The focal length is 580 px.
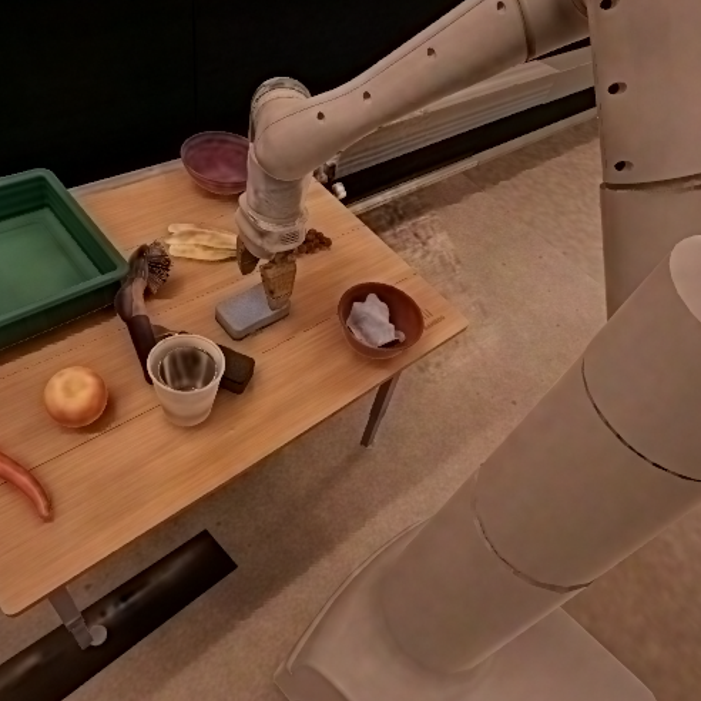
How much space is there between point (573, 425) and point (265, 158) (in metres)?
0.433

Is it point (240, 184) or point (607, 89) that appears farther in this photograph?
point (240, 184)

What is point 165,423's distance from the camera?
0.795m

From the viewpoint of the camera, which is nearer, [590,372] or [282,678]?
[590,372]

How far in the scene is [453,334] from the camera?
1.019 meters

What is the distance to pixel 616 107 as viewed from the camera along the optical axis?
0.492 meters

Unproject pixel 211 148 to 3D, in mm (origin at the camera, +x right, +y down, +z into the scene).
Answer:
(-270, -392, 1127)

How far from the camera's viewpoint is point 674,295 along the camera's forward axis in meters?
0.356

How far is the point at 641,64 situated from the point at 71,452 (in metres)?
0.743

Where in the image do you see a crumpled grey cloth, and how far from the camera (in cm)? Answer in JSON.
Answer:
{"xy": [379, 331], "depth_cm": 89.9}

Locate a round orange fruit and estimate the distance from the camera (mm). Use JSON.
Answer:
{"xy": [89, 392], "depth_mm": 729}

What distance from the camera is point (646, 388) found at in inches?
14.98

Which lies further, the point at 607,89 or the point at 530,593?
the point at 530,593

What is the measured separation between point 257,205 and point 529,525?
494 mm

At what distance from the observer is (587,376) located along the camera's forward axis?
0.433 m

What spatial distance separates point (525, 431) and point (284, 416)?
1.349 feet

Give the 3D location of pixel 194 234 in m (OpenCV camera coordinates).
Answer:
(-0.267, -0.199, 0.995)

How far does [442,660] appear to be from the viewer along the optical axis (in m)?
0.766

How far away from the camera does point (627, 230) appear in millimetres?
527
